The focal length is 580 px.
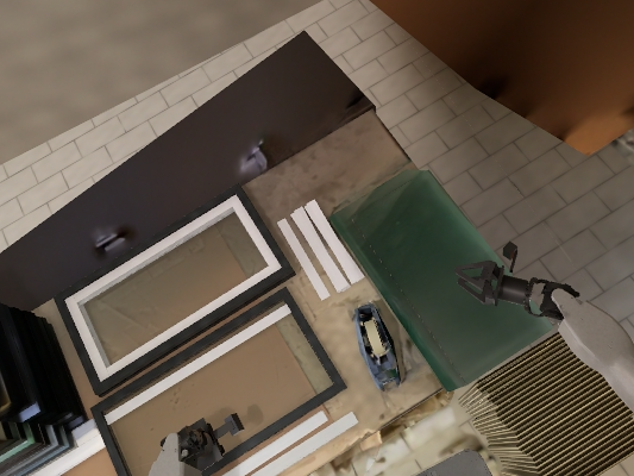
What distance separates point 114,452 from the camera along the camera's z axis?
1.488 m

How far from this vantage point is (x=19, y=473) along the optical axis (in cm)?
145.3

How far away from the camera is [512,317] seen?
1429mm

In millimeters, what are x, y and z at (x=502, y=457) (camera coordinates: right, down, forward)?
(681, 806, 2111)

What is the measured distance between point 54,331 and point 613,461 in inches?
63.15

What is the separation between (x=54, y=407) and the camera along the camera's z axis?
1.426 meters

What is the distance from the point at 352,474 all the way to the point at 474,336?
0.997 meters

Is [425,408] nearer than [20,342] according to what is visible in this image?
No

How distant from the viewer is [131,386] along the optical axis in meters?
1.542

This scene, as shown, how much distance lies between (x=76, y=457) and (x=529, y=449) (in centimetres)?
123.5

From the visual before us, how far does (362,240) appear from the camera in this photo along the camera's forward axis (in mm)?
1562

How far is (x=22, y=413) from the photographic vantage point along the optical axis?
1361mm

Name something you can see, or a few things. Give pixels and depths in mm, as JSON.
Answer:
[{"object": "long white strip", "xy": [313, 421], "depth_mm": 1457}, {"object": "short matboard", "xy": [338, 250], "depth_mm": 1599}]

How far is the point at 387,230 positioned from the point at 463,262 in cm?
21.7

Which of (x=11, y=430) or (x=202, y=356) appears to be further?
(x=202, y=356)

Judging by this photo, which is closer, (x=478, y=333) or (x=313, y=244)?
(x=478, y=333)

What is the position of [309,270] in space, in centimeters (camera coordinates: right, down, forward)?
(-2.0, 9.1, 160.2)

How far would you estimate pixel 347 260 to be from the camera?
5.203ft
